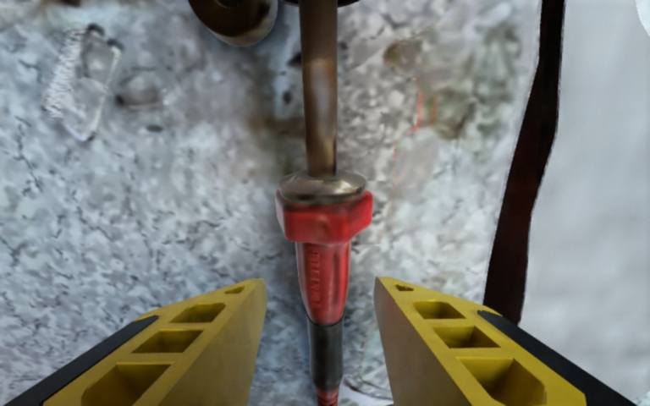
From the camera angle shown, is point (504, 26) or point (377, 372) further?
point (377, 372)

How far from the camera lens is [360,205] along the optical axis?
0.212 ft

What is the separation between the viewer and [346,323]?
0.11 m

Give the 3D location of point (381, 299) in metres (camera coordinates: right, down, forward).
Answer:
(0.021, 0.035, 0.082)

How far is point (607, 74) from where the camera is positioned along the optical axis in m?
0.09

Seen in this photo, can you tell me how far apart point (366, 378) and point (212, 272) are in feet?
0.32

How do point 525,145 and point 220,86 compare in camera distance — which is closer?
point 220,86

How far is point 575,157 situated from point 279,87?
0.13m

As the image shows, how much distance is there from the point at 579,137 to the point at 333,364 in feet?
0.46

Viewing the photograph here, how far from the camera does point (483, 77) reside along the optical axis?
0.08m

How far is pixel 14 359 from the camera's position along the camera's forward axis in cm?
11.5

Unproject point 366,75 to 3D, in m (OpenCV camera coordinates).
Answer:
(0.015, -0.045, 0.079)

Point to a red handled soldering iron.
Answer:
(314,208)

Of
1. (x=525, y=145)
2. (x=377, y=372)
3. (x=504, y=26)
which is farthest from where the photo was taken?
(x=525, y=145)

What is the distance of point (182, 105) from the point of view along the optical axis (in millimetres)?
82

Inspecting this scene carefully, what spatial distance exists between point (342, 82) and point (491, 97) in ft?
0.18

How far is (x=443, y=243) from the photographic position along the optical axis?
9.6 cm

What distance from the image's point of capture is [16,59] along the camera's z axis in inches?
3.07
